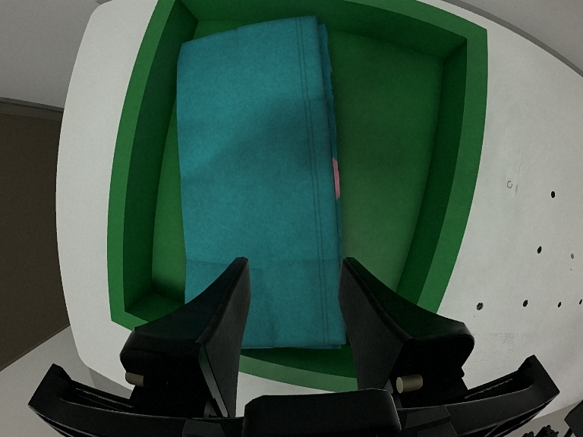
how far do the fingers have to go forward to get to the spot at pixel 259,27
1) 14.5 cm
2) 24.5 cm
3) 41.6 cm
1
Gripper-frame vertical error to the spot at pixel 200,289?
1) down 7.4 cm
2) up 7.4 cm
1
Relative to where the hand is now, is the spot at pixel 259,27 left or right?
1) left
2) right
1
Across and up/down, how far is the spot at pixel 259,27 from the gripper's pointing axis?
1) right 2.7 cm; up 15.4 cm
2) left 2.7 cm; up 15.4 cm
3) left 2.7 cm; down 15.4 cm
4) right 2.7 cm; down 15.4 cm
2
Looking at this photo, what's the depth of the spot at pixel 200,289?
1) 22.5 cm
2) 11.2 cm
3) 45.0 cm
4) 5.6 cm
1
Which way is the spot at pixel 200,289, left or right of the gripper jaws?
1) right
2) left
2
